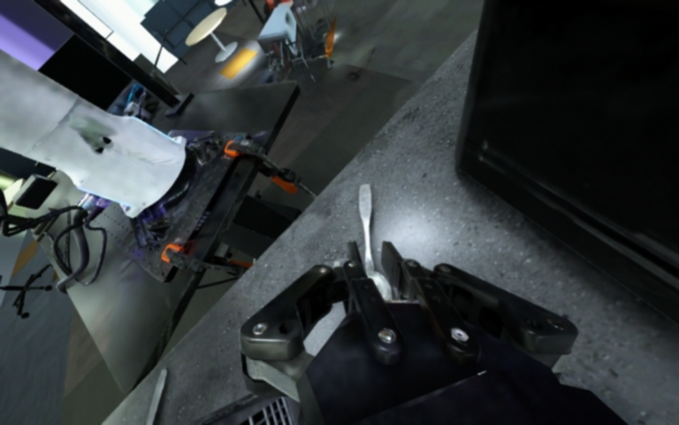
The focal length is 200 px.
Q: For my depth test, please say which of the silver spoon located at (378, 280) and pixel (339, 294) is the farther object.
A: The silver spoon located at (378, 280)
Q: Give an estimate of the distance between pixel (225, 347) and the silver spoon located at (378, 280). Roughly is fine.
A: About 21 cm
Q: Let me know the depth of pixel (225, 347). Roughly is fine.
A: About 25 cm
